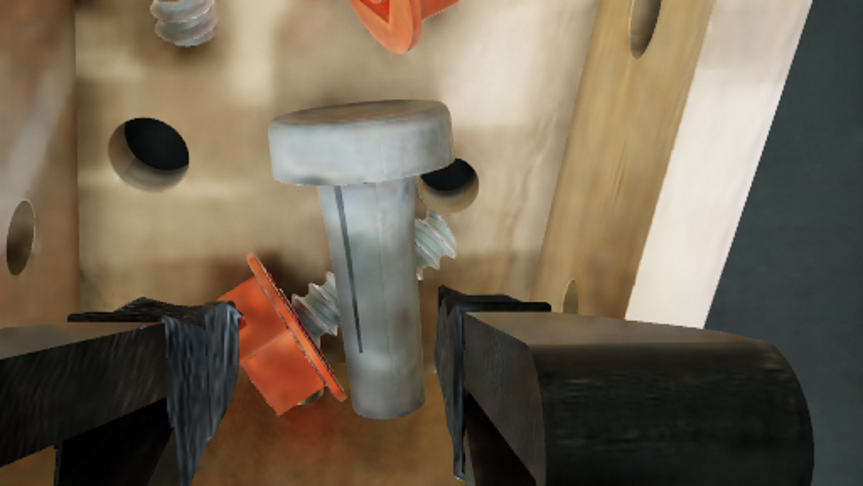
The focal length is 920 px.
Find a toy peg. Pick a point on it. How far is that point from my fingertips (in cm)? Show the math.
Where the fingertips would meet: at (343, 320), depth ≈ 14.7 cm
Toy peg: at (383, 365), depth ≈ 16.5 cm
Forward = object depth - fingertip depth = 16.5 - 14.7 = 1.8 cm
Right of the fingertips ≈ 0.6 cm
Down from the fingertips ≈ 1.0 cm
Total distance = √(forward² + right² + down²) = √(1.8² + 0.6² + 1.0²) = 2.1 cm
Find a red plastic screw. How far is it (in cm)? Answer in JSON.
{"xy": [268, 363], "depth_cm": 16.5}
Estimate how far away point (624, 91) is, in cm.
14.3
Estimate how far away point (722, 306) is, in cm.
21.3
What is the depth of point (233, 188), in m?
0.183
